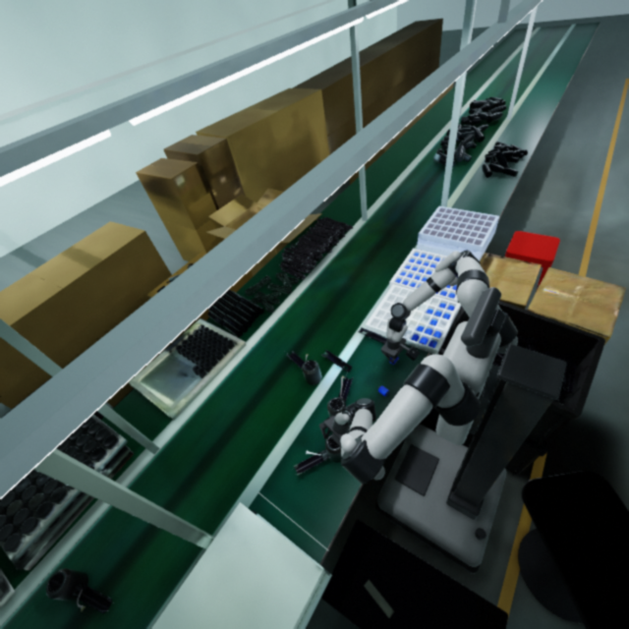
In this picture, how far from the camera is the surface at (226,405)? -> 1.5 metres.
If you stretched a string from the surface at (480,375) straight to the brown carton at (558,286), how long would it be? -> 1.2 metres.
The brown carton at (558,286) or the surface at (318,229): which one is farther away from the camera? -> The surface at (318,229).
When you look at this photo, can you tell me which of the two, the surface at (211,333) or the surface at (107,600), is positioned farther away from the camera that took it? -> The surface at (211,333).
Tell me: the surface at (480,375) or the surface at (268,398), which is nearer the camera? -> The surface at (480,375).
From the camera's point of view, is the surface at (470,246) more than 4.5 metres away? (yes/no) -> No.
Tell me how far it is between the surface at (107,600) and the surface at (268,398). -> 0.8 metres.
